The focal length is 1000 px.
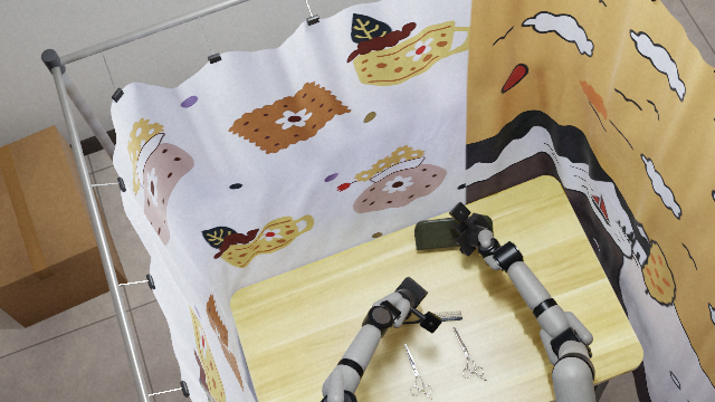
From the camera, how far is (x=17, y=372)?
3.536 m

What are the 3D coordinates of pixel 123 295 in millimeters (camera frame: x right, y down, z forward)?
(-850, 343, 3626)

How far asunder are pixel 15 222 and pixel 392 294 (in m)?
1.561

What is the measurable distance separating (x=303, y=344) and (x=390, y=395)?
0.276 metres

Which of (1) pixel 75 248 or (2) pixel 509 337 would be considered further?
(1) pixel 75 248

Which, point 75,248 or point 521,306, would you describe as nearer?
point 521,306

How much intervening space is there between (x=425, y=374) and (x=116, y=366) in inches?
53.22

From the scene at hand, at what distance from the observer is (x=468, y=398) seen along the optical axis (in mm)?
2602

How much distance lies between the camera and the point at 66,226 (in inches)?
132.54

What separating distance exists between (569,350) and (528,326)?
16.06 inches

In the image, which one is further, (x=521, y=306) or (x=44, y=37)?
(x=44, y=37)

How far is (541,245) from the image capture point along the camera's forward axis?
276.6 centimetres

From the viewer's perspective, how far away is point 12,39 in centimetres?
321.5

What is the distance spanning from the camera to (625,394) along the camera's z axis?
10.858 feet

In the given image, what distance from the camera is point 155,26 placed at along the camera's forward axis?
1.821 meters

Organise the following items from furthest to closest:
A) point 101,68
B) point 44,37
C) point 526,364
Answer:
point 101,68 → point 44,37 → point 526,364

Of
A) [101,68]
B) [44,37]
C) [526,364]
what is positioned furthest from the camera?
[101,68]

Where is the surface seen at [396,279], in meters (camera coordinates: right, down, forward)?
(0.107, 0.218, 2.761)

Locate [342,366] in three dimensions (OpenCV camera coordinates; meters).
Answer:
(-0.034, 0.374, 2.248)

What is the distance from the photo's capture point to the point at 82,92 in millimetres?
3568

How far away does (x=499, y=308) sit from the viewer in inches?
106.24

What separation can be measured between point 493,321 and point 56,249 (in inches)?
60.01

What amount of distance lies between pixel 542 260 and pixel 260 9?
142.3cm
